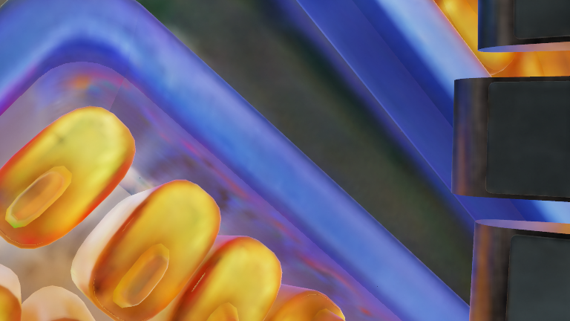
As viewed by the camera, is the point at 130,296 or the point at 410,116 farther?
the point at 410,116

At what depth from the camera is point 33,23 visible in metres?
0.15

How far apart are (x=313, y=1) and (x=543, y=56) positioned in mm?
94

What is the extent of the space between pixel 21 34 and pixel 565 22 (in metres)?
0.12

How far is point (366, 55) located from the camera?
0.845ft

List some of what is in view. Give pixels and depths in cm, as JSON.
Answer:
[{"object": "yellow-orange container", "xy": [123, 248], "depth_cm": 16.0}]

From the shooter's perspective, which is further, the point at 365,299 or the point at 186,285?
the point at 365,299

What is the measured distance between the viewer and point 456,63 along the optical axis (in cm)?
20.0

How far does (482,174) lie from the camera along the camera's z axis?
0.412 ft

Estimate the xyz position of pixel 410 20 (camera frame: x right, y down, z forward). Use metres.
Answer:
(0.040, -0.044, 0.196)

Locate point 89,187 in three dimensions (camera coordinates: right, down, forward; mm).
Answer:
(-50, 7, 158)

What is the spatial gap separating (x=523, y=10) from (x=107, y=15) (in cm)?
10.1

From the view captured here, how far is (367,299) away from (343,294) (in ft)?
0.04

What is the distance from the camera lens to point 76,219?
0.515 feet

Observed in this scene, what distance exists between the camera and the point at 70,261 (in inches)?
8.77

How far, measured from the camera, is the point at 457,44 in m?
0.20

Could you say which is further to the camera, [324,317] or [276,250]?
[276,250]

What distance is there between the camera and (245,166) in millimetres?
171
